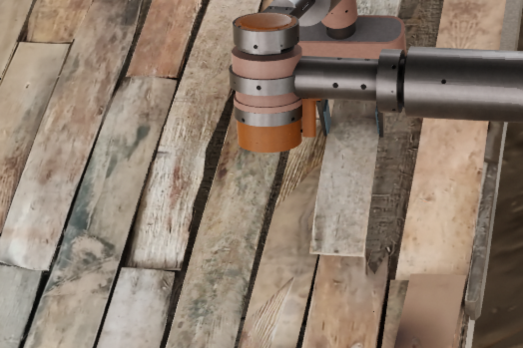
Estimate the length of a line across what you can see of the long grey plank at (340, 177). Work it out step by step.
Actual span ≈ 6.5 cm
Endpoints: (320, 175), (373, 181)
Span in pixels = √((373 - 320)² + (181 - 175)²) = 53 px
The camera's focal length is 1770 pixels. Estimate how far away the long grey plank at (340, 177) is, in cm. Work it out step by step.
Depth = focal length × actual span / span in pixels = 1770 × 6.5 / 53 = 217.1 cm
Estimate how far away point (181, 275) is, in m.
2.095
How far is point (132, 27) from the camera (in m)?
2.412
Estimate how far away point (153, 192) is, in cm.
217.4
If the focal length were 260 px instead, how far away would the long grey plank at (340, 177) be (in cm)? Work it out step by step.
Depth = focal length × actual span / span in pixels = 260 × 6.5 / 53 = 31.9 cm
